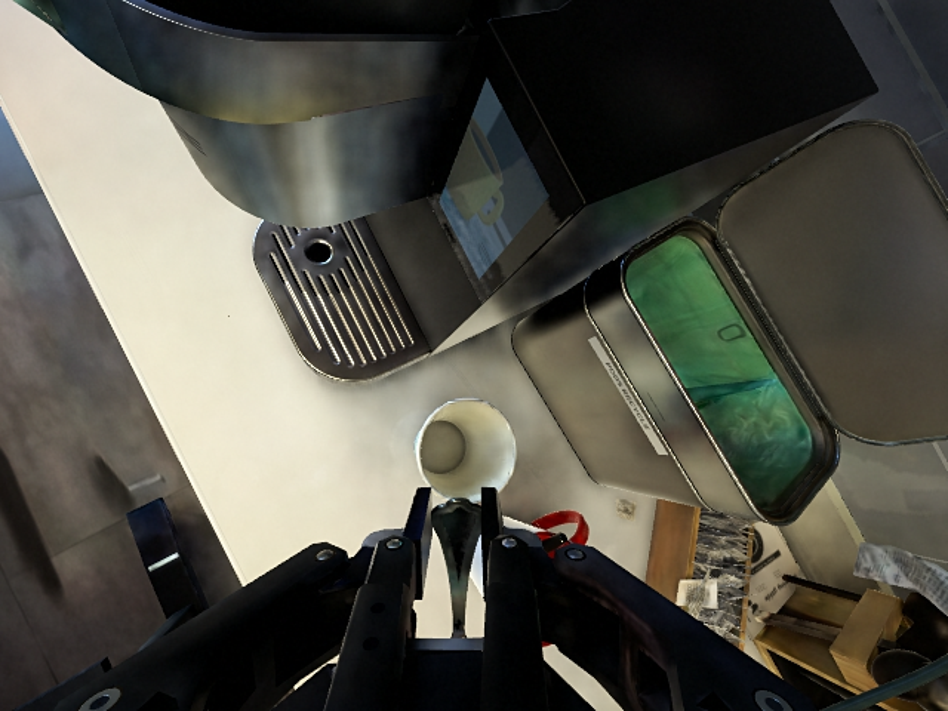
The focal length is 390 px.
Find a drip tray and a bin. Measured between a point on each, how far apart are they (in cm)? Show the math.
Drip tray: pixel (311, 292), depth ≈ 38.6 cm
Bin: pixel (861, 243), depth ≈ 27.1 cm
Offset across the image ≈ 43.2 cm
Depth offset = 38.6 − 27.1 = 11.5 cm
Total distance = √(offset across the image² + depth offset²) = √(43.2² + 11.5²) = 44.7 cm
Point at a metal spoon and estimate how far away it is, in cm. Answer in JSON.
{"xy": [455, 542], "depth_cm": 15.8}
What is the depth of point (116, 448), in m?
1.040
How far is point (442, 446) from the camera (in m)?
0.431
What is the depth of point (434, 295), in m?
0.331
